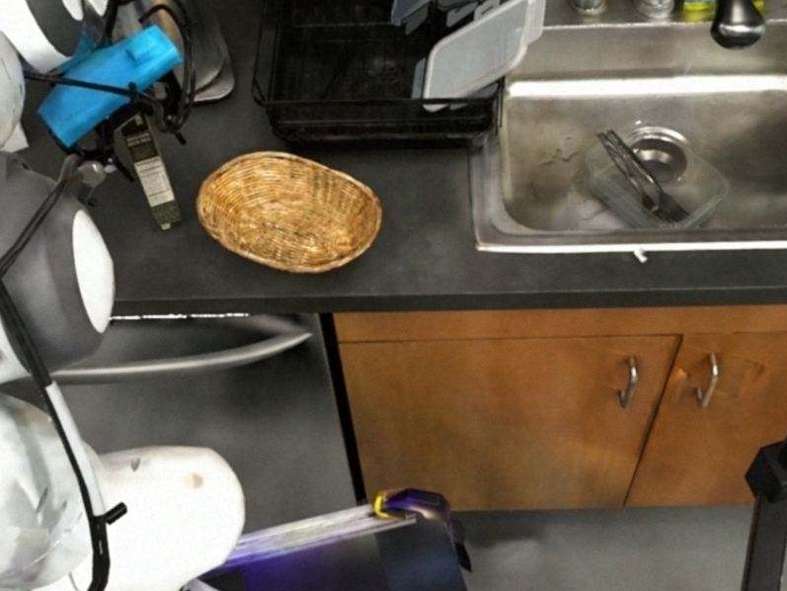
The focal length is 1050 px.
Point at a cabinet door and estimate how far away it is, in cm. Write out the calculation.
Pixel: (548, 401)
Endpoints: (353, 427), (651, 420)
Apparent size = sqrt((651 - 353)^2 + (427 - 420)^2) = 298 px
Physical size: about 45.3 cm
Distance from the camera = focal length * physical size / apparent size = 1050 * 45.3 / 298 = 159.6 cm
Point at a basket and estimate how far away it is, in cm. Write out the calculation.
Pixel: (363, 237)
Endpoints: (201, 185), (374, 239)
Apparent size = sqrt((374 - 201)^2 + (239 - 185)^2) = 181 px
Physical size: about 22.9 cm
Distance from the camera = focal length * physical size / apparent size = 1050 * 22.9 / 181 = 132.8 cm
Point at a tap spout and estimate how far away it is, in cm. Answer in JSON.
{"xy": [741, 31], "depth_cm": 123.1}
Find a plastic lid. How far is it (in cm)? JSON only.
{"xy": [509, 38], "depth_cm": 124.8}
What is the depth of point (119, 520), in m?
0.788
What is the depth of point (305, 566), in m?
1.162
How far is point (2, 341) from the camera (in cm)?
52.9
